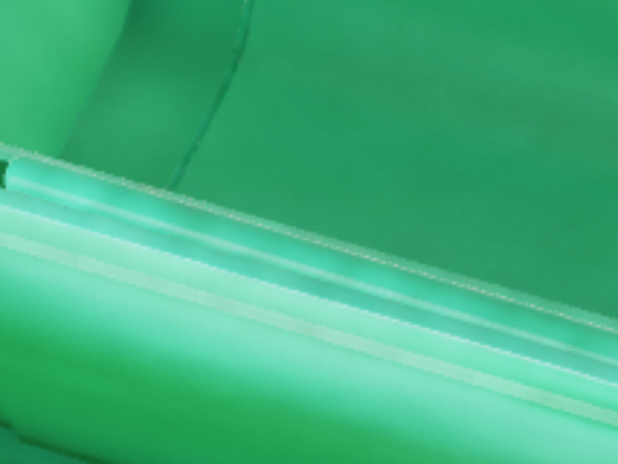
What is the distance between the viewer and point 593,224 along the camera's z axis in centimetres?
40.8

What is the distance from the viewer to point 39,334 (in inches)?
14.88

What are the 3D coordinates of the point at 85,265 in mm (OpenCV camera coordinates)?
(-22, 3, 359)

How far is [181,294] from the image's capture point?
356 mm

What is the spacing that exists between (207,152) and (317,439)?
50 millimetres

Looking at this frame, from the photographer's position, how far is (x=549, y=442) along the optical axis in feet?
1.168

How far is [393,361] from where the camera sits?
352 millimetres

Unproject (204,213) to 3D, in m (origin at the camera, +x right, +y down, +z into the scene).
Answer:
(-0.010, -0.002, 0.352)

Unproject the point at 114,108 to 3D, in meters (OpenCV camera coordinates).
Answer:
(-0.023, -0.014, 0.420)

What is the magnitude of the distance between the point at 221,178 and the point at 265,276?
0.208ft

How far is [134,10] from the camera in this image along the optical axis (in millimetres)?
428

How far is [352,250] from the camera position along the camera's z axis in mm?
351

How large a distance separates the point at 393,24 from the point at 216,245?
76 millimetres

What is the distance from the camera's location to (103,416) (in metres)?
0.392

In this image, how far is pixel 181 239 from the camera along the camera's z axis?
35.2 centimetres
